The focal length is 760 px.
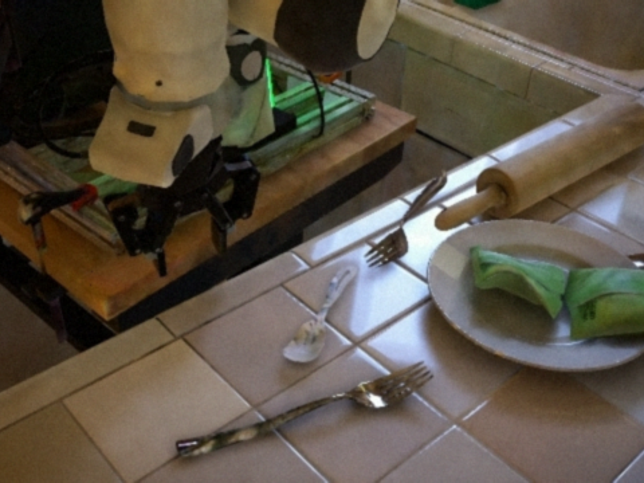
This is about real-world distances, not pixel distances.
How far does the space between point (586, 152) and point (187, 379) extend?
0.518 meters

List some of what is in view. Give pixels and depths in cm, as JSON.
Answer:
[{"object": "silver fork", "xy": [370, 399], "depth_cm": 60.4}, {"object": "spoon", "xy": [307, 334], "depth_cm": 66.2}, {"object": "rolling pin", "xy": [616, 129], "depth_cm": 88.9}, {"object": "utensil", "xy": [425, 195], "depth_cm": 83.8}, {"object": "green packet", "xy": [619, 307], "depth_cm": 65.4}]

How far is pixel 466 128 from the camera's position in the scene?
1325 millimetres

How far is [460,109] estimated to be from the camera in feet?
4.325

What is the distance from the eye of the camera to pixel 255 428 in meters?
0.575

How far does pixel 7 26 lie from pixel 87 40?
40.9 cm

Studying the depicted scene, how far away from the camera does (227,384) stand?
0.618 meters

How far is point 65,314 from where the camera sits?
5.829ft

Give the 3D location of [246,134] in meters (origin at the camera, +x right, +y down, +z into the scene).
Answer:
(-0.102, -0.143, 1.016)

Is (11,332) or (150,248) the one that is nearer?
(150,248)

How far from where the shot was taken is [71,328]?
1.743 meters

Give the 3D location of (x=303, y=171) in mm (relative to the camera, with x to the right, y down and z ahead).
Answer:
(-26, -100, 1073)

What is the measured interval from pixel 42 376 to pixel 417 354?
1.024 feet

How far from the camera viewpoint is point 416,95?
1.388 m

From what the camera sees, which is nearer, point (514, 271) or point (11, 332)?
point (514, 271)

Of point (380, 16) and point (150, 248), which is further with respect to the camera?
point (150, 248)

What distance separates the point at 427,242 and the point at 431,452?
26.8 centimetres

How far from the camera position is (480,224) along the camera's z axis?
30.26 inches
